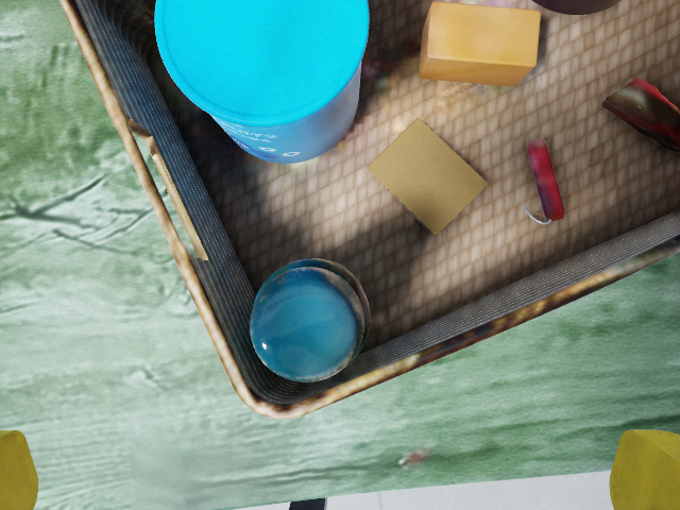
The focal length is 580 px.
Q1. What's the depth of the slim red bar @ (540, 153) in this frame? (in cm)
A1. about 37.6 centimeters

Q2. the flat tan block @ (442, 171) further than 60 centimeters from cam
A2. nope

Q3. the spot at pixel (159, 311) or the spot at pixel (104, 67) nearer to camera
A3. the spot at pixel (104, 67)

